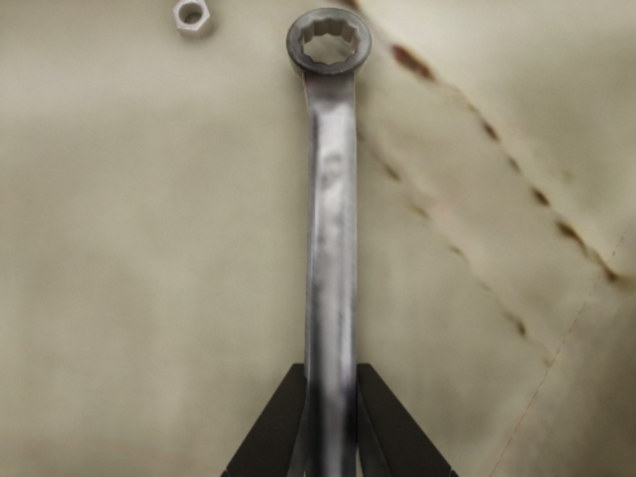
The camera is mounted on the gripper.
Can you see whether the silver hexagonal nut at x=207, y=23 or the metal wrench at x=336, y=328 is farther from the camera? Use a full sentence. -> Seen from the camera, of the silver hexagonal nut at x=207, y=23 and the metal wrench at x=336, y=328 the further one is the silver hexagonal nut.
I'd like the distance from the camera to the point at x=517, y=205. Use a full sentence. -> From where the picture was taken, the point at x=517, y=205 is about 0.112 m away.
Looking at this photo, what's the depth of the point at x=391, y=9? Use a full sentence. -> The point at x=391, y=9 lies at roughly 0.108 m from the camera.
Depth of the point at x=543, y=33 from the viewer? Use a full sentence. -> The z-distance from the camera to the point at x=543, y=33 is 0.106 m.
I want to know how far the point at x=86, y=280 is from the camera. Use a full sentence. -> In this image, the depth of the point at x=86, y=280 is roughly 0.106 m.
